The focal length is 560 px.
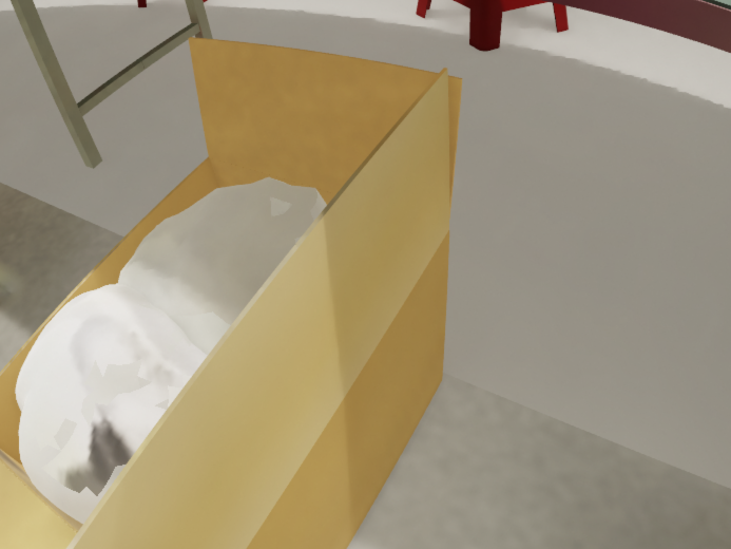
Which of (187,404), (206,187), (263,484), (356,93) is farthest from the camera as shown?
(206,187)

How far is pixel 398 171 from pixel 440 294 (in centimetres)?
27.5

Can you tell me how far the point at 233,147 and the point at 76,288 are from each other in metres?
0.296

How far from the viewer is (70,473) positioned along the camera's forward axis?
1.605 feet

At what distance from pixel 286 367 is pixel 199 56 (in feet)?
1.623

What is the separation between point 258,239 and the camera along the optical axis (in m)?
0.581

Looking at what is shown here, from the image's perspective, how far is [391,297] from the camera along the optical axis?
22.44 inches

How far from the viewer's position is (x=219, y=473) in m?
0.373

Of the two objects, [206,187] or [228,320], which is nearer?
[228,320]

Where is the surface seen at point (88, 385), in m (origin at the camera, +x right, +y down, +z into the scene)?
(-0.273, 0.107, 0.499)

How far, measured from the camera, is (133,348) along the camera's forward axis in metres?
0.523

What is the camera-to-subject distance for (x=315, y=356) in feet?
1.502

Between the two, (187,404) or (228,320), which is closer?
(187,404)

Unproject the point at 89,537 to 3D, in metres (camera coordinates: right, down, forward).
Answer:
(-0.155, 0.146, 0.264)

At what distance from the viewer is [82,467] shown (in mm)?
488

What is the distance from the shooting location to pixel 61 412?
1.600ft

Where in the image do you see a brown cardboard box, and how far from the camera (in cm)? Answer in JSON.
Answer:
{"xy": [269, 522], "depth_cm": 46.9}
